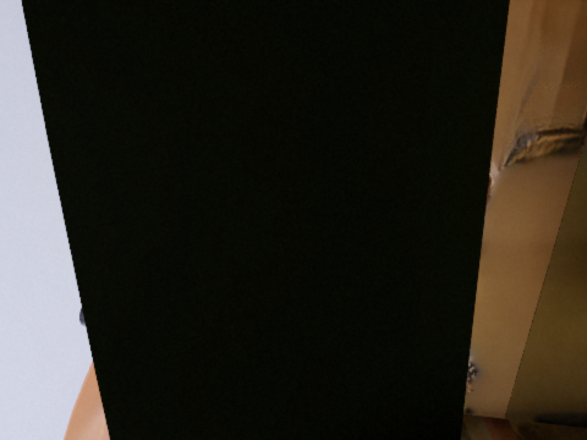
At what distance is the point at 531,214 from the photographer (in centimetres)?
31.4

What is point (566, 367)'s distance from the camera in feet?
1.158

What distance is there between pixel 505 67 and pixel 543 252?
15.9cm

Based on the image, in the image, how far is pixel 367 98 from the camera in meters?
0.038

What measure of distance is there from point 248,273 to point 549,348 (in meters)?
0.409

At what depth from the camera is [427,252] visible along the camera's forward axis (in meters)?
0.043

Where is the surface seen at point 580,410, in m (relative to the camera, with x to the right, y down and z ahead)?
(0.282, 0.187, 0.365)

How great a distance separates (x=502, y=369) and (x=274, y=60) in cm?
41.6

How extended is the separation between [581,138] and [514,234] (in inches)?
3.52

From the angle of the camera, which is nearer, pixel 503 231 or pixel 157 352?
pixel 157 352

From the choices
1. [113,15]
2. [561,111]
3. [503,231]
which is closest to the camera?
[113,15]

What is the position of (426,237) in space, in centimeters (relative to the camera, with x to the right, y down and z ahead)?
(1.5, 0.2, 4.2)

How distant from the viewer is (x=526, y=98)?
288 millimetres

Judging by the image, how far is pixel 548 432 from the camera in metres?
0.403

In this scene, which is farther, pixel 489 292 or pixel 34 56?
pixel 489 292

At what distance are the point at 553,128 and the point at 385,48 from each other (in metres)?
0.327

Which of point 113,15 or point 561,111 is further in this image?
point 561,111

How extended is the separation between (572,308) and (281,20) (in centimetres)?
40.4

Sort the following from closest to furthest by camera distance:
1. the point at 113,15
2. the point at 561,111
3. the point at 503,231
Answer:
the point at 113,15, the point at 561,111, the point at 503,231

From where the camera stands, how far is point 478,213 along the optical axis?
4.1 centimetres

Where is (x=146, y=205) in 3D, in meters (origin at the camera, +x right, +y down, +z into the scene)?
(-0.015, -0.001, 0.041)

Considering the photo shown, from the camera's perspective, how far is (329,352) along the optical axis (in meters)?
0.046

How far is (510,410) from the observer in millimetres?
374
